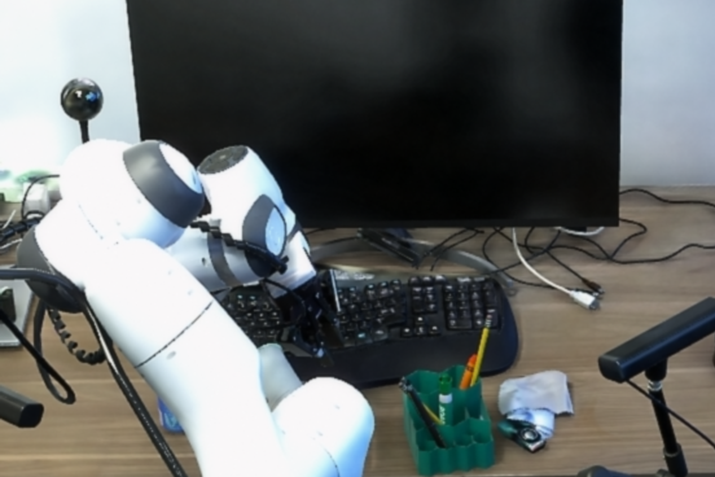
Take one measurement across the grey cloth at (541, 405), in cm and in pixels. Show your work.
Actual span ~ 10.1 cm
Opposite edges: (500, 413), (571, 400)
Apparent span = sqrt((571 - 500)**2 + (413 - 400)**2) = 72 px
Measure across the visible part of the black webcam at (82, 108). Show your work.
Actual span ~ 5.7 cm
Opposite edges: (69, 116), (103, 96)
Apparent span = sqrt((103 - 69)**2 + (116 - 96)**2) = 39 px
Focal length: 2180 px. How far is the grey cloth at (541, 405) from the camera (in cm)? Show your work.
Depth = focal length * actual span / apparent span = 2180 * 10.1 / 72 = 305.8 cm
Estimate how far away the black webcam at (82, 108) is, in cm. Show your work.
Depth = focal length * actual span / apparent span = 2180 * 5.7 / 39 = 318.6 cm
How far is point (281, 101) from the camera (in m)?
3.203
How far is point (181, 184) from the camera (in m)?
2.307
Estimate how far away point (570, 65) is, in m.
3.157
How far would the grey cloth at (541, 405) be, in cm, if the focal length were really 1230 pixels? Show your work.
Depth = focal length * actual span / apparent span = 1230 * 10.1 / 72 = 172.5 cm
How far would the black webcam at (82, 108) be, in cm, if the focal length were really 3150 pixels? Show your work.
Depth = focal length * actual span / apparent span = 3150 * 5.7 / 39 = 460.4 cm
